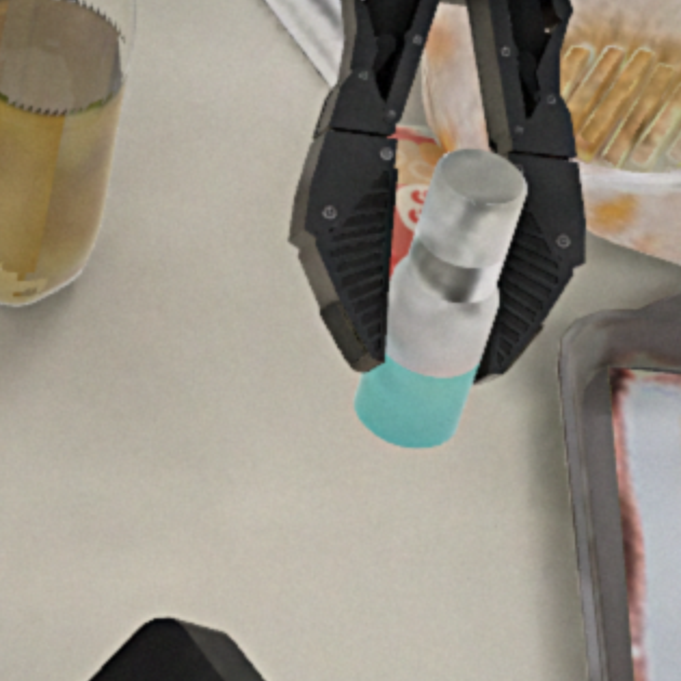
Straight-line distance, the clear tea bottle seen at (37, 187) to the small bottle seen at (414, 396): 0.2m.
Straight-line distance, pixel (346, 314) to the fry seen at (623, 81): 0.3m.
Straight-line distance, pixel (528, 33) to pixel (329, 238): 0.1m.
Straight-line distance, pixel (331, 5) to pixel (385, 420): 0.4m.
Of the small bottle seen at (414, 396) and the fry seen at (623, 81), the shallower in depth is the small bottle.
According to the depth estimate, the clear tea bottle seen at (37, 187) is 1.7m from the camera.
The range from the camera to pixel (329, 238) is 1.5m.
